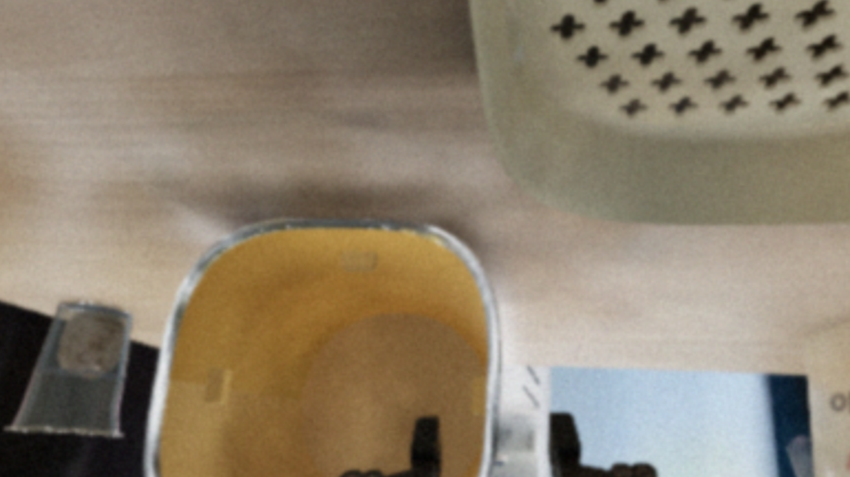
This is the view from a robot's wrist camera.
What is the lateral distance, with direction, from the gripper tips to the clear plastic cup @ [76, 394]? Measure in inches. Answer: left by 11.3in
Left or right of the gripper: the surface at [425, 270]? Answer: left
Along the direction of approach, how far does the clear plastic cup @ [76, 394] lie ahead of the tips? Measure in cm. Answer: 15.6cm
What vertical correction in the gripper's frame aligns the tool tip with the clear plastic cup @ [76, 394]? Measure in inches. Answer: down by 3.7in
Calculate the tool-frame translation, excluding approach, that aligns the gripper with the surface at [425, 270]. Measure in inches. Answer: left by 1.3in, up by 0.8in
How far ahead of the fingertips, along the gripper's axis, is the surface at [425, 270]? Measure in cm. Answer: 10.6cm
